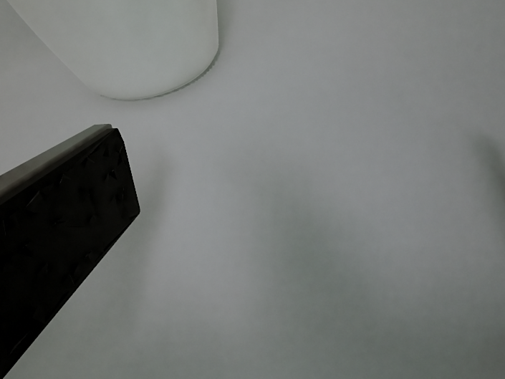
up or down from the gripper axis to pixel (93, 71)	Up
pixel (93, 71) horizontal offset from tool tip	Left 0.083 m
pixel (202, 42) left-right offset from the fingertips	Left 0.048 m
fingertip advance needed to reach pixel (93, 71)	0.057 m
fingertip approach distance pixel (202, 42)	0.074 m
